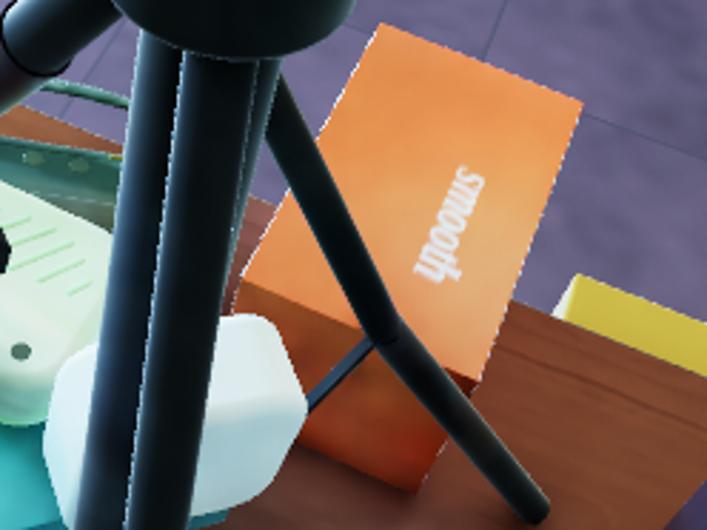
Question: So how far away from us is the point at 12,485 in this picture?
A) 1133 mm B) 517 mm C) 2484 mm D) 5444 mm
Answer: B

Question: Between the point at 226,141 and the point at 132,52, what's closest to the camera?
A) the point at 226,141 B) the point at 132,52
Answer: A

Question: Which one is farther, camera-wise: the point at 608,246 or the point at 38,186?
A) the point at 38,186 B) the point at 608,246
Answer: B

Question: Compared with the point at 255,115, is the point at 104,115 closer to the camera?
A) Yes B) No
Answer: B

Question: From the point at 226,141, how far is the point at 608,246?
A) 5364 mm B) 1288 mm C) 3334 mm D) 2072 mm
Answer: D

